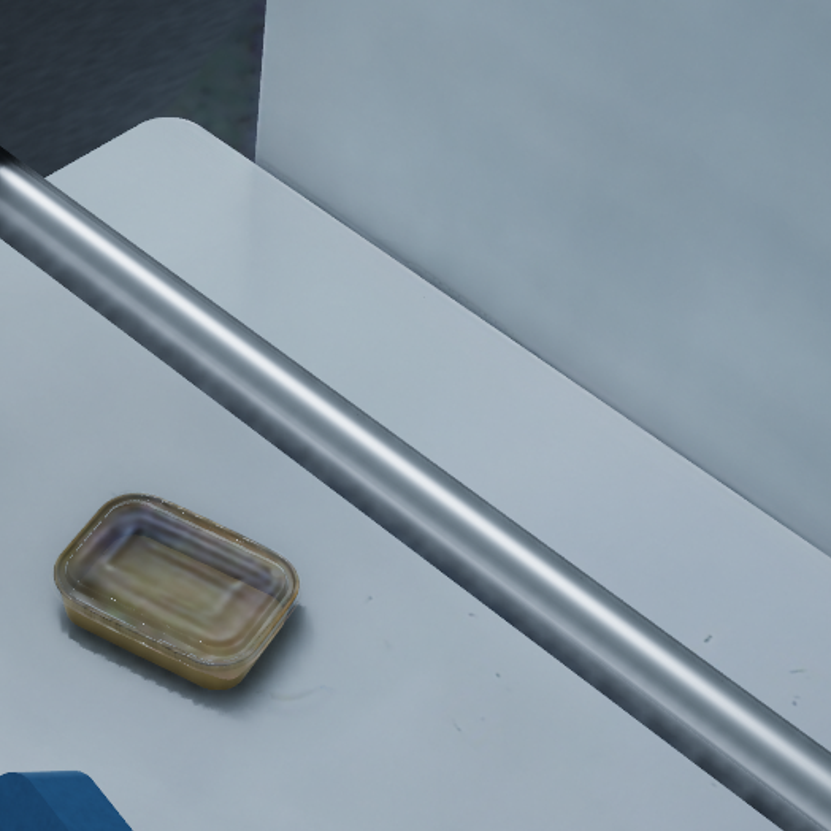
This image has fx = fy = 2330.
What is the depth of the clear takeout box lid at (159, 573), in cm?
175.0
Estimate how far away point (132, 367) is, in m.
1.88
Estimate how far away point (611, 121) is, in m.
1.71
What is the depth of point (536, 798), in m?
1.61
